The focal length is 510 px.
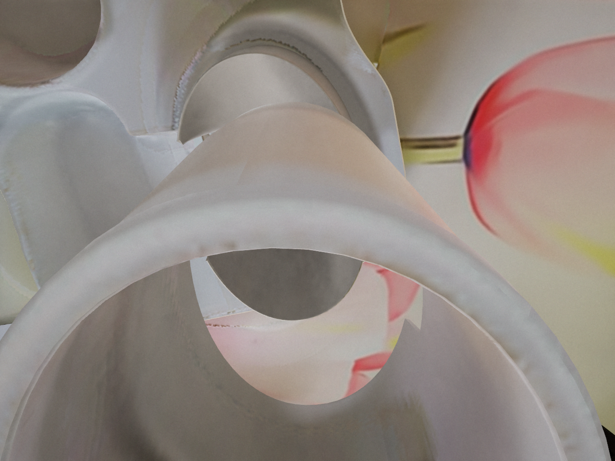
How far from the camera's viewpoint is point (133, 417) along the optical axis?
0.422 feet

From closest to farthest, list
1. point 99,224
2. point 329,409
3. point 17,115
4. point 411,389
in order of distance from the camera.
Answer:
point 411,389, point 329,409, point 17,115, point 99,224

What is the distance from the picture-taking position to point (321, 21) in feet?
0.715

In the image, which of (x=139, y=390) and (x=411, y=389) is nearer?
(x=139, y=390)

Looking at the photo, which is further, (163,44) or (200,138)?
(200,138)

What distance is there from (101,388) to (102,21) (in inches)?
6.73

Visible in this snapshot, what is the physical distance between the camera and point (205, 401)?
175mm

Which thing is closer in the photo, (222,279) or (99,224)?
(222,279)

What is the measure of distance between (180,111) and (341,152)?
164mm

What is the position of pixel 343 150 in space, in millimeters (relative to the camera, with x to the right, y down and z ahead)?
(7, -15, 93)

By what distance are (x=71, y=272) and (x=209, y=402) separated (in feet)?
0.439

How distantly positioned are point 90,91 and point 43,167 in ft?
0.222

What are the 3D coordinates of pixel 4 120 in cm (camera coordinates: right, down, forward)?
(-14.4, -5.2, 24.0)

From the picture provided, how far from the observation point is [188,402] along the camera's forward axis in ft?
0.537

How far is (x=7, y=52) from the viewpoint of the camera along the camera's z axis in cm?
25.2

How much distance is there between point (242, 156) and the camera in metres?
0.082

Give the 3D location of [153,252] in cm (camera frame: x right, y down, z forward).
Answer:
(-1.7, 0.2, 5.5)

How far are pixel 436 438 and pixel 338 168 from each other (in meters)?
0.103

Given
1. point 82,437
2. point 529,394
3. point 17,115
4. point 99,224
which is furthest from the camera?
point 99,224

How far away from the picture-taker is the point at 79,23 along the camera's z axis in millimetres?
255

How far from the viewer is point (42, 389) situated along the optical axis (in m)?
0.077

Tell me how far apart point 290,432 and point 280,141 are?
0.140 m

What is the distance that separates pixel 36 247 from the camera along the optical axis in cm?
26.1
